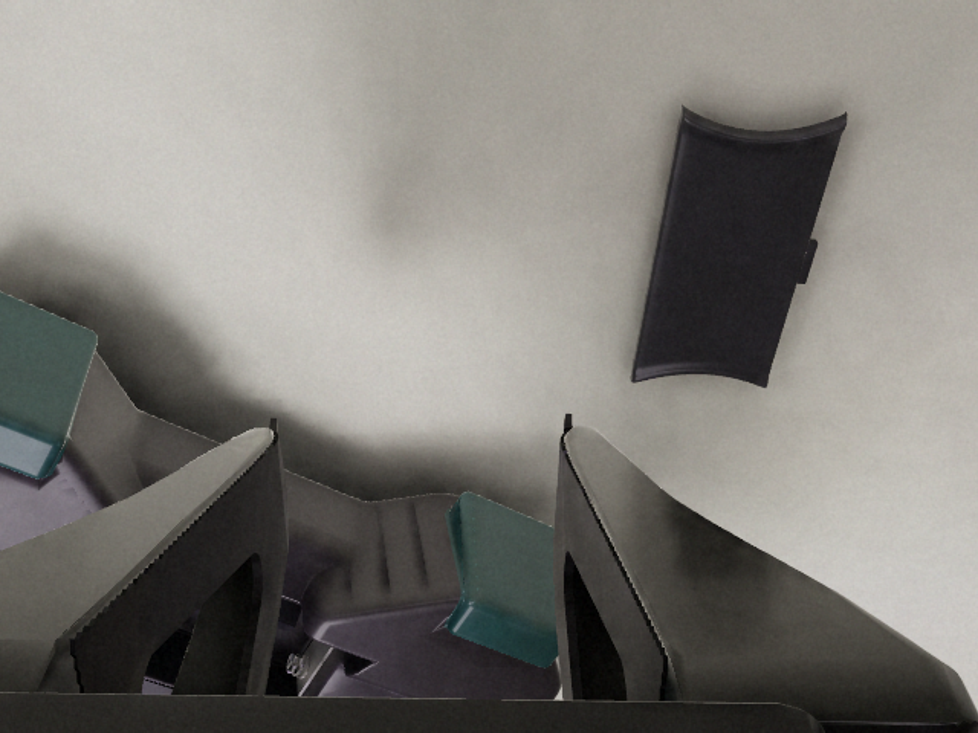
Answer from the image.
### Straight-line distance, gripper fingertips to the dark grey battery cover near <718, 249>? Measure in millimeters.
56

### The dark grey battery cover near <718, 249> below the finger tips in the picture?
no

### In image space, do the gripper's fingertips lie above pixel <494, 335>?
no

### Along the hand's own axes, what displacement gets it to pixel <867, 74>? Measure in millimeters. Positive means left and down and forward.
[-58, -42, 30]

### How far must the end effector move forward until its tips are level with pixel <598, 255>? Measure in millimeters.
38

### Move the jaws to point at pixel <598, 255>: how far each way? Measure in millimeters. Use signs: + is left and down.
[-25, -13]

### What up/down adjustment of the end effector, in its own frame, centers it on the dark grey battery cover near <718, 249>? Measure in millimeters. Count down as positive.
-15

